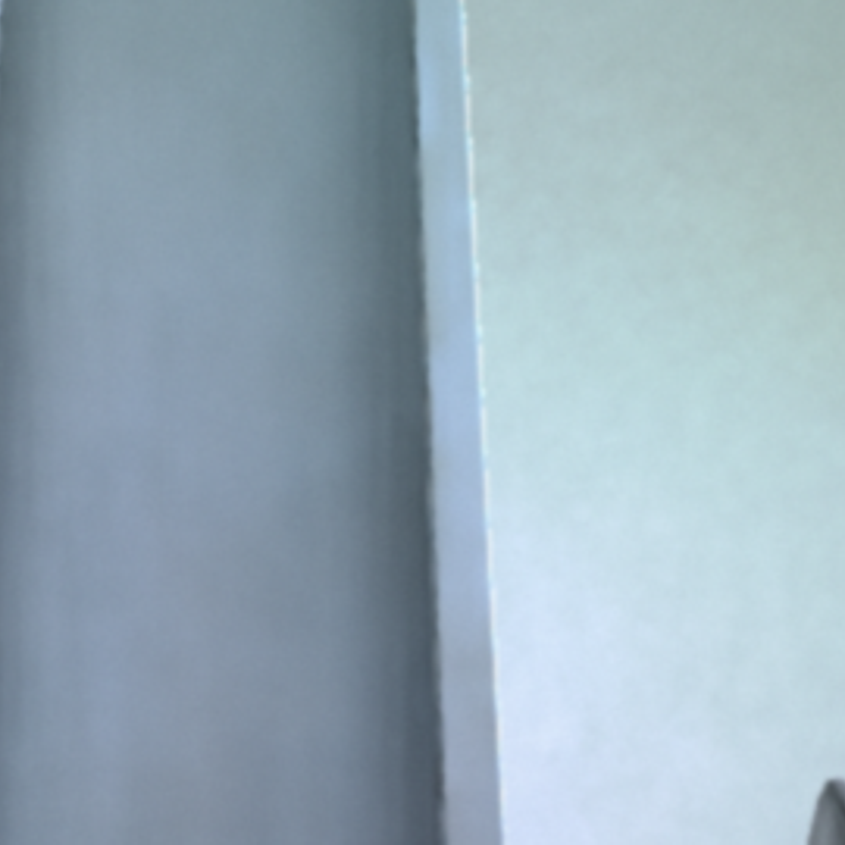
### Using the camera on the wrist, should the hand be nudged up or down to point right at the point at column 183, row 599?
up

### Robot, is the point at column 39, row 564 under 6 centimetres from your finger tips? (yes/no)
yes

